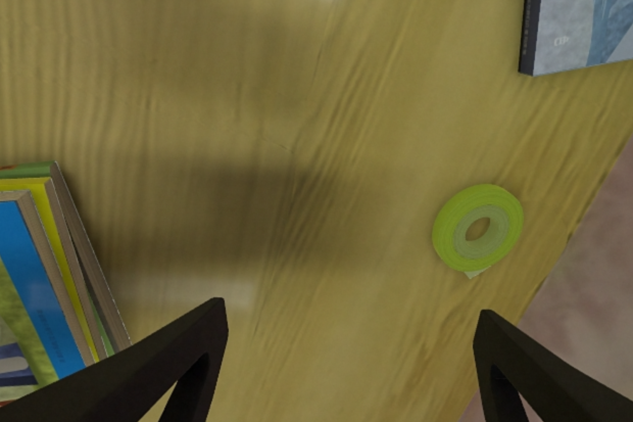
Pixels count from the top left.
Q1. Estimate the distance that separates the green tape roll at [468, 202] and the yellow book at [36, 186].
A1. 240 mm

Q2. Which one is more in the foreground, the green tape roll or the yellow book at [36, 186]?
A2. The yellow book

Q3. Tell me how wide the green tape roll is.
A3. 67 mm

